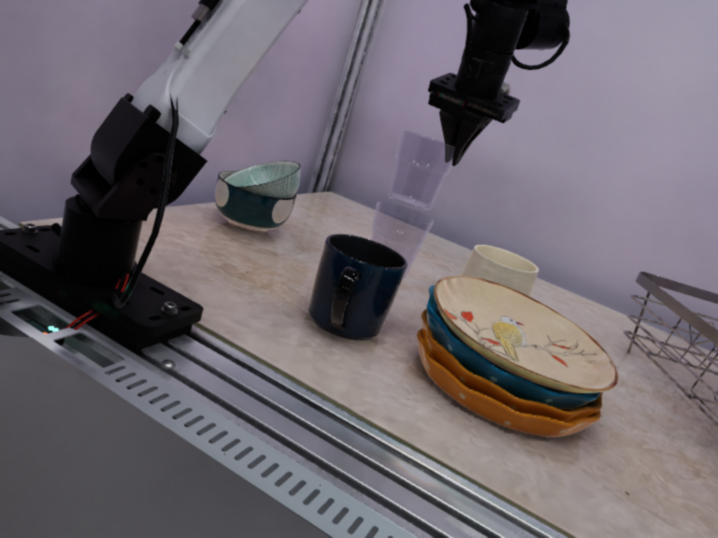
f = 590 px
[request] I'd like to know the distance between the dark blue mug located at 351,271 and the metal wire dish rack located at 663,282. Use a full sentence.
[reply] The real-world distance between the dark blue mug located at 351,271 and the metal wire dish rack located at 663,282 is approximately 517 mm.
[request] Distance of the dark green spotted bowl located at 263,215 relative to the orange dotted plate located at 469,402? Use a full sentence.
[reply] From the orange dotted plate located at 469,402 to the dark green spotted bowl located at 263,215 it is 401 mm.
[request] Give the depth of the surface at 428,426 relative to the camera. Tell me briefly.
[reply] The depth of the surface at 428,426 is 501 mm.
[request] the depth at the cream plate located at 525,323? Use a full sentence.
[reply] Measured from the camera, the cream plate located at 525,323 is 652 mm away.
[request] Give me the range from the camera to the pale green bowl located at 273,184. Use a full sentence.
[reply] The pale green bowl located at 273,184 lies at roughly 787 mm from the camera.
